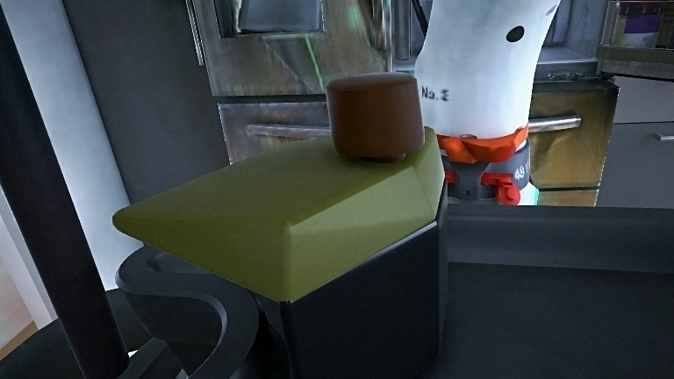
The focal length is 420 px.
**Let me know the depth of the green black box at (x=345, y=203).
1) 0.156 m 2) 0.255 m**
1)

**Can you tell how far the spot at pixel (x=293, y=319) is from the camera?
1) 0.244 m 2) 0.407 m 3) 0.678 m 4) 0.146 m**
4)

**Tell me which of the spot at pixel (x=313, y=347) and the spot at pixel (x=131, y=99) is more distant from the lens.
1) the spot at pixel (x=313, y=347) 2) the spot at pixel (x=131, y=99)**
2)

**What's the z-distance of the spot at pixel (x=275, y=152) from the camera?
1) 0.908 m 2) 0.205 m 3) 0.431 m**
2)

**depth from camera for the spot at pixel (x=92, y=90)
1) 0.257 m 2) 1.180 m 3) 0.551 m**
2)

